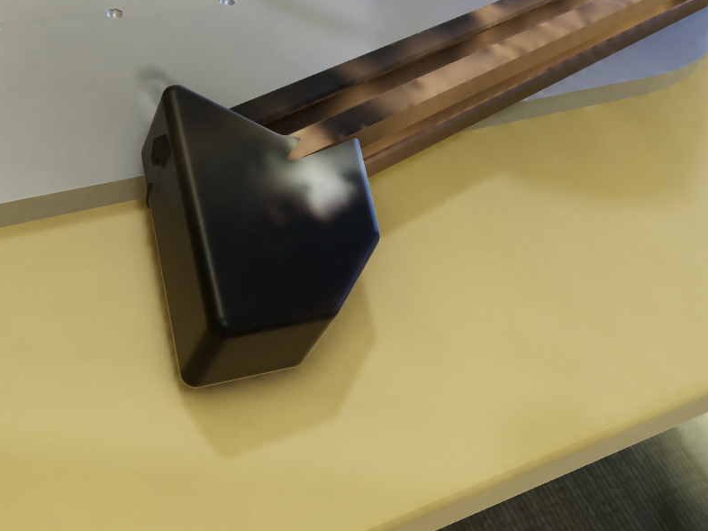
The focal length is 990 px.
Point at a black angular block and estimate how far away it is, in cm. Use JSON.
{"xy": [231, 271], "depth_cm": 22.8}
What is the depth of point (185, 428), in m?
0.235
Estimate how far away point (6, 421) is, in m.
0.226
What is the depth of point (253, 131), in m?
0.258
